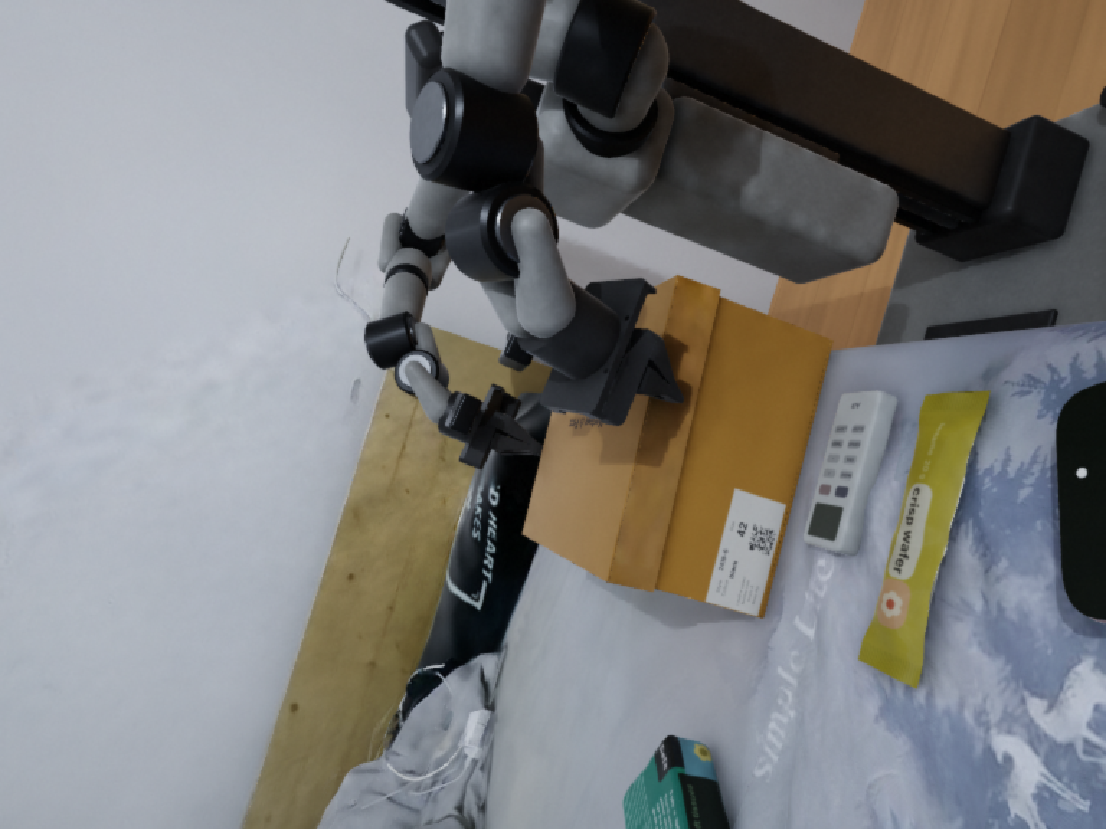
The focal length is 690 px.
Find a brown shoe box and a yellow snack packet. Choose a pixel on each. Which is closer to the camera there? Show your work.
Brown shoe box: at (763, 452), depth: about 57.7 cm
Yellow snack packet: at (897, 649), depth: about 41.2 cm
Depths: 41.2 < 57.7
Answer: yellow snack packet
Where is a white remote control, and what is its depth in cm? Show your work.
Pixel: (863, 410)
Edges: (829, 549), (870, 391)
Size in the image = sqrt((870 - 829)^2 + (549 - 391)^2) = 163 px
Actual size: about 11.9 cm
Distance from the camera = focal length * actual size / size in the image = 690 * 11.9 / 163 = 50.4 cm
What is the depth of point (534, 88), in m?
0.732
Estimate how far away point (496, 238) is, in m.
0.408
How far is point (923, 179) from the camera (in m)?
0.808
